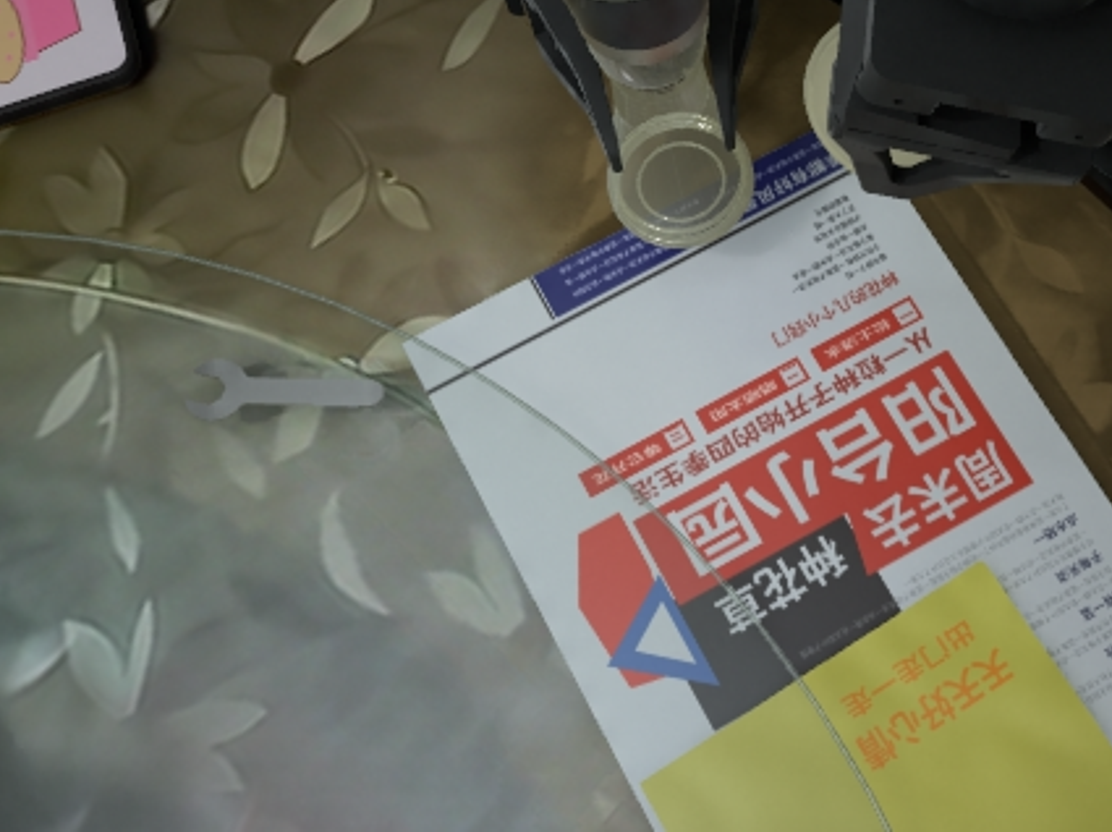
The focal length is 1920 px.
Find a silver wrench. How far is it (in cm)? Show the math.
Position in the image: (370, 393)
Edge pixels: (225, 389), (384, 389)
Apparent size = 384 − 225 = 159 px
Physical size ≈ 6.4 cm
Depth = focal length × physical size / apparent size = 1920 × 6.4 / 159 = 77.3 cm
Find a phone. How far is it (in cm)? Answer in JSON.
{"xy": [22, 37], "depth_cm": 84.6}
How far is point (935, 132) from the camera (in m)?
0.462
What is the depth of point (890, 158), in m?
0.524
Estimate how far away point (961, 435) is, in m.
0.761
